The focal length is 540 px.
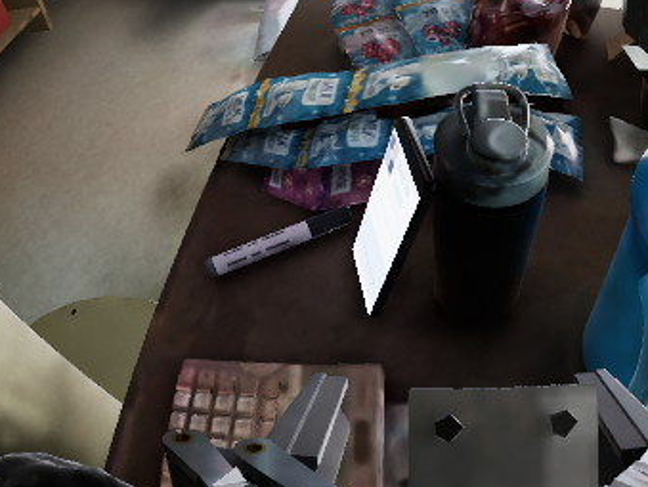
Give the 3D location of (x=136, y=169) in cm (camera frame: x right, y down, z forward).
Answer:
(-60.7, -21.9, 166.3)

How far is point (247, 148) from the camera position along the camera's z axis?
536 mm

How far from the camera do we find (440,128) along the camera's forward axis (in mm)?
307

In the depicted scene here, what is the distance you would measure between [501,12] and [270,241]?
0.34 m

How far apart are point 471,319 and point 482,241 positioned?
0.11m

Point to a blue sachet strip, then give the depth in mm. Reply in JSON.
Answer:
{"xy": [415, 75], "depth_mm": 492}

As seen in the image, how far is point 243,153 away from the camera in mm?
534

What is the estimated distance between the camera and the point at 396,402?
391mm

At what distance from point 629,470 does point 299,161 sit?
1.437 ft

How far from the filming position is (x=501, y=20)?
0.51 metres

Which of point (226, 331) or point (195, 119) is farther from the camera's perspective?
point (195, 119)

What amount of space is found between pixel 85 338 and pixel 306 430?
863 millimetres

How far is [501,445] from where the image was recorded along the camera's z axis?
70 mm

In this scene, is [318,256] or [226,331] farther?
[318,256]

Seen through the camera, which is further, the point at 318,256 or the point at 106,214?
the point at 106,214

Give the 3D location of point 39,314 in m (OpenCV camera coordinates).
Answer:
(-0.805, 0.220, 1.385)

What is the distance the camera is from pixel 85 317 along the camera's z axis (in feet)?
3.02

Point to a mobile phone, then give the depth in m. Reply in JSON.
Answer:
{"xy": [402, 174], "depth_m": 0.351}

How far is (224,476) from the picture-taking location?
117 mm
